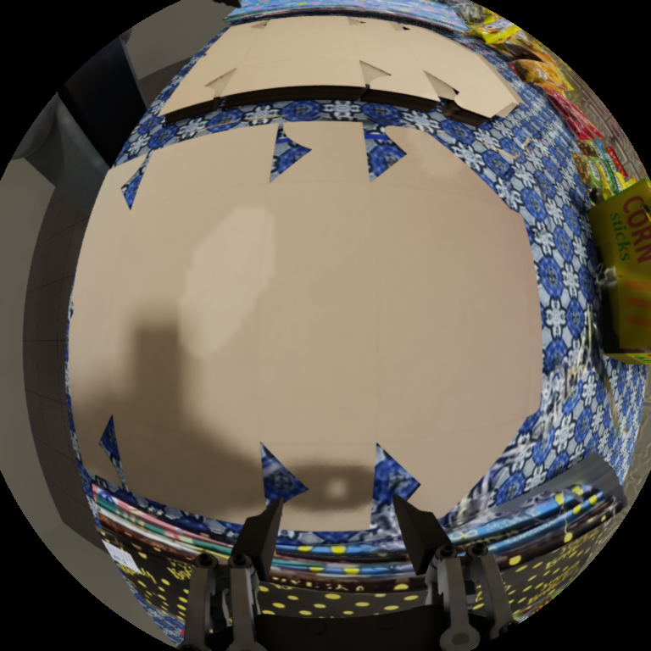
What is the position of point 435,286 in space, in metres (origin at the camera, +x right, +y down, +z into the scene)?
(0.070, -0.025, 0.145)

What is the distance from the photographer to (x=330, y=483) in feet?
0.440

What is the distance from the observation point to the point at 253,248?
0.147m

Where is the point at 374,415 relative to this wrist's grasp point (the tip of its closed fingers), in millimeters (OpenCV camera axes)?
(22, -51, 14)

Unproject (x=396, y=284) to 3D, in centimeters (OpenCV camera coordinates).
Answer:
(4.4, -2.5, 14.5)

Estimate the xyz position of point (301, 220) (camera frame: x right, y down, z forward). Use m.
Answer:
(-0.016, -0.068, 0.149)

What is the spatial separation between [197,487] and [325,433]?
0.105 m

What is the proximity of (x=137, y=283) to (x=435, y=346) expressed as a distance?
214 mm

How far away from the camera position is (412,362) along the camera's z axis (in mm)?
141

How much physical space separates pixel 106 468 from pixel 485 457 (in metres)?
0.317

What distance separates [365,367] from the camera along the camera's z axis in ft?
0.462

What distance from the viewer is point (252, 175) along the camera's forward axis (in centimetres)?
15.2

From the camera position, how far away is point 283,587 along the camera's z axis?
9.5 centimetres

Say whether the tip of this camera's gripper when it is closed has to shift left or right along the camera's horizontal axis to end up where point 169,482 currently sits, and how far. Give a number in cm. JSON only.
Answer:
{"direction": "left", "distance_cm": 12.5}

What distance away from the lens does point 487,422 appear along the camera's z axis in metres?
0.137

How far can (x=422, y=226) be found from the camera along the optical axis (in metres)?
0.149

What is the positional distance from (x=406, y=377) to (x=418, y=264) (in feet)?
0.236

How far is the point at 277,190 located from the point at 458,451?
0.220 meters

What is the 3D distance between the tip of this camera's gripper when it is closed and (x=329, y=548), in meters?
0.059

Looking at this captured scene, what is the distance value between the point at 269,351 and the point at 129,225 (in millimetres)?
168

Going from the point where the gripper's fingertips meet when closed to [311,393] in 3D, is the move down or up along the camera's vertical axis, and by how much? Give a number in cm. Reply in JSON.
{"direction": "up", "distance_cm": 6.5}

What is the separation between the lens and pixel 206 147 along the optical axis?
0.512 feet
